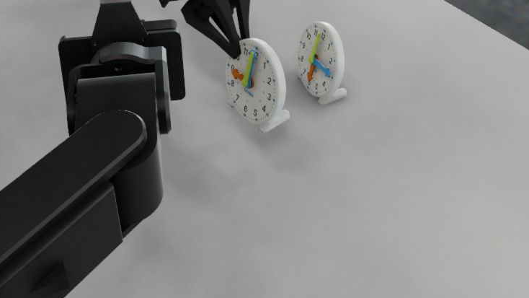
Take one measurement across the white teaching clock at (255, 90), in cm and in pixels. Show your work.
Physical size: about 10.2 cm
Edge pixels: (249, 38), (261, 132)
Size in the image = sqrt((261 - 249)^2 + (132 - 38)^2) = 95 px
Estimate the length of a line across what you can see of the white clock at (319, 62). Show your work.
Physical size: about 10.2 cm
Edge pixels: (317, 21), (322, 104)
Size in the image = sqrt((322 - 317)^2 + (104 - 21)^2) = 83 px
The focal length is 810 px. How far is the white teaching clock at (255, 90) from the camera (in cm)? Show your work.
Depth = focal length * physical size / size in the image = 810 * 10.2 / 95 = 87.0 cm
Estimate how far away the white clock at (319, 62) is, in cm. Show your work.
Depth = focal length * physical size / size in the image = 810 * 10.2 / 83 = 99.5 cm
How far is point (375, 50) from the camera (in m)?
1.078
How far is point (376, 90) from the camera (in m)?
1.011
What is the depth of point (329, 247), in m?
0.815
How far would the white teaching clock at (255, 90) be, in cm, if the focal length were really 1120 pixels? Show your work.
Depth = focal length * physical size / size in the image = 1120 * 10.2 / 95 = 120.3 cm
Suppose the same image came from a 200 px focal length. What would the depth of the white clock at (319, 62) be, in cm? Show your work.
Depth = focal length * physical size / size in the image = 200 * 10.2 / 83 = 24.6 cm
